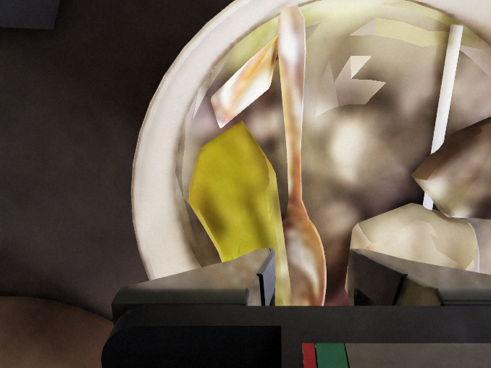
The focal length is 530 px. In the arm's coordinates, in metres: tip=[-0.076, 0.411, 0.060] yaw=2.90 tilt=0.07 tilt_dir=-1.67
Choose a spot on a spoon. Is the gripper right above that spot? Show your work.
Spoon: pixel (304, 262)
Going straight down, the gripper lands at: (300, 178)
Error right in the image ≈ 0.002 m
Error up in the image ≈ -0.047 m
Image right, in the arm's axes = (cos(yaw), sin(yaw)) = (cos(2.90), sin(2.90)) = (-0.971, 0.239)
Image up, in the arm's axes = (-sin(yaw), cos(yaw)) = (-0.239, -0.971)
Move = error right × image right + error up × image up = 0.002 × (-0.971, 0.239) + (-0.047) × (-0.239, -0.971) = (0.009, 0.046) m
Target = tip + move = (-0.076, 0.411) + (0.009, 0.046) = (-0.067, 0.457) m
Distance to move = √(0.009² + 0.046²) = 0.047 m
Lined up (within 0.02 m)? 0.047 ≥ 0.02, so no
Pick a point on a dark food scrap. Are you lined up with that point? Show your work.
Dark food scrap: pixel (481, 183)
Going straight down, the gripper lands at: (300, 178)
Error right in the image ≈ 0.089 m
Error up in the image ≈ -0.002 m
Image right, in the arm's axes = (cos(yaw), sin(yaw)) = (cos(2.90), sin(2.90)) = (-0.971, 0.239)
Image up, in the arm's axes = (-sin(yaw), cos(yaw)) = (-0.239, -0.971)
Move = error right × image right + error up × image up = 0.089 × (-0.971, 0.239) + (-0.002) × (-0.239, -0.971) = (-0.086, 0.023) m
Target = tip + move = (-0.076, 0.411) + (-0.086, 0.023) = (-0.162, 0.434) m
Distance to move = √((-0.086)² + 0.023²) = 0.089 m
Lined up (within 0.02 m)? 0.089 ≥ 0.02, so no
